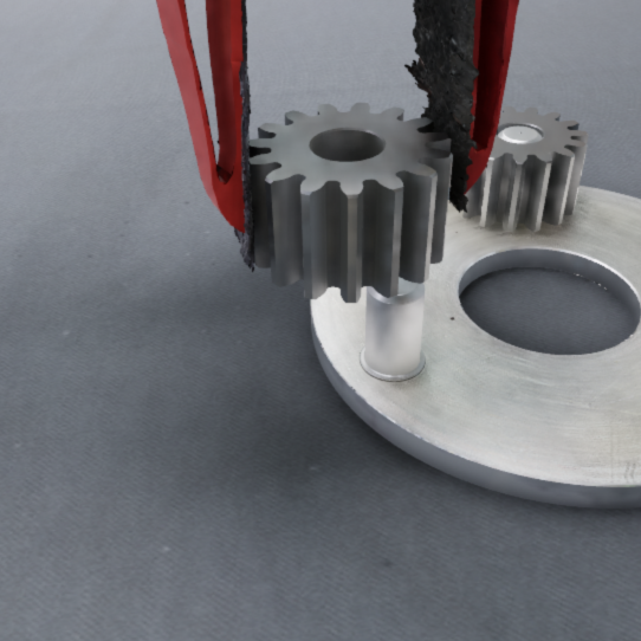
<question>Camera distance of the metal gear at (319, 207) in mm? Reply in plain English.</question>
<answer>The camera is separated from the metal gear at (319, 207) by 146 millimeters.</answer>
<question>depth from camera for the surface at (496, 590)
(in mm) Reply in plain English.</question>
<answer>In this image, the depth of the surface at (496, 590) is roughly 165 millimeters.</answer>
<question>closer to camera: the surface at (54, 415) or the surface at (92, 614)? Reply in plain English.</question>
<answer>Between the surface at (54, 415) and the surface at (92, 614), the lens is nearest to the surface at (92, 614).</answer>
<question>Depth of the surface at (463, 319) from the viewer in mm? Reply in plain English.</question>
<answer>The surface at (463, 319) lies at roughly 221 millimeters from the camera.</answer>
<question>Which object has the greater depth, the surface at (358, 47) or the surface at (360, 629)? Reply in plain English.</question>
<answer>Between the surface at (358, 47) and the surface at (360, 629), the one lying at greater depth is the surface at (358, 47).</answer>
<question>What's the distance from my viewpoint to the surface at (453, 557) in mm? Reply in plain English.</question>
<answer>From the viewpoint of this photo, the surface at (453, 557) is 171 millimeters away.</answer>
<question>Straight-line distance, the metal gear at (319, 207) to the surface at (92, 614) in mm? Reply in plain English.</question>
<answer>As the crow flies, the metal gear at (319, 207) to the surface at (92, 614) is 96 millimeters.</answer>
<question>distance from the surface at (463, 319) to the surface at (453, 557) in mm? Reply in plain English.</question>
<answer>As the crow flies, the surface at (463, 319) to the surface at (453, 557) is 72 millimeters.</answer>
